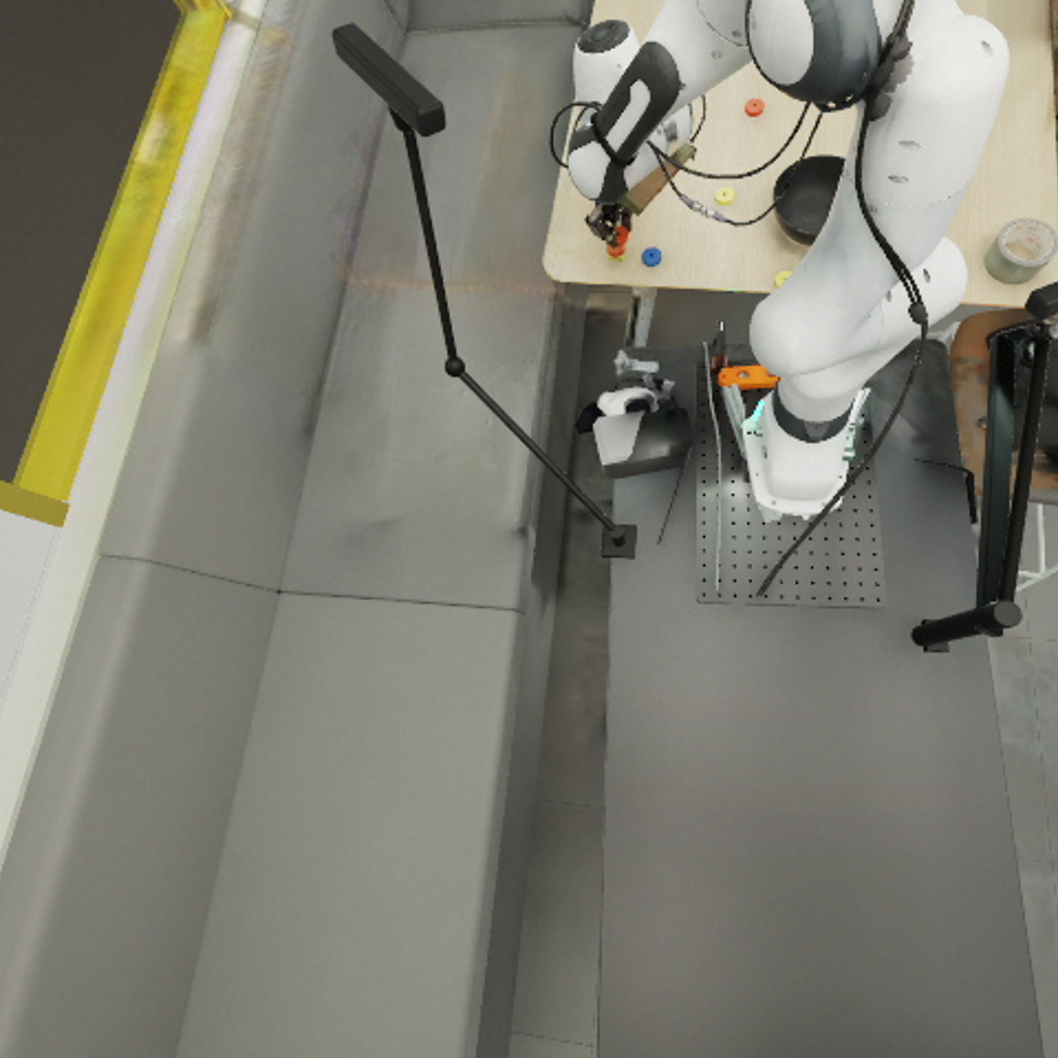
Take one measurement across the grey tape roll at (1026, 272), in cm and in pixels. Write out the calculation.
Physical span ~ 9.4 cm
Edge pixels: (997, 233), (1044, 268)
Span in the image = sqrt((1044 - 997)**2 + (268 - 233)**2) = 59 px
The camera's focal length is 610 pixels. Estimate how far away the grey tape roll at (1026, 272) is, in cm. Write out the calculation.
Distance = focal length * physical span / span in the image = 610 * 9.4 / 59 = 97.2 cm
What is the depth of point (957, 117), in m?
0.477
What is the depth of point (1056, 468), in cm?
117.3
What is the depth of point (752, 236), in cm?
114.4
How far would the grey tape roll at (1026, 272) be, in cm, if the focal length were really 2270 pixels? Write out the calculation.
Distance = focal length * physical span / span in the image = 2270 * 9.4 / 59 = 361.7 cm
